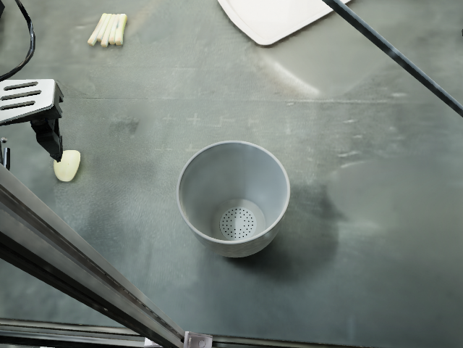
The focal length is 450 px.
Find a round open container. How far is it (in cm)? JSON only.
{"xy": [206, 180], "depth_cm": 56.1}
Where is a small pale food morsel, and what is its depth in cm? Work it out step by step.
Position in the image: (64, 169)
Opposite edges: (53, 165), (78, 165)
Span in pixels = 78 − 53 = 25 px
Real span ≈ 3.5 cm
Depth = focal length × real span ÷ span in pixels = 450 × 3.5 ÷ 25 = 63.0 cm
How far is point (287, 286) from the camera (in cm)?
55.0
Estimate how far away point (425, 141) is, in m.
0.626
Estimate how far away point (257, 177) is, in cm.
56.5
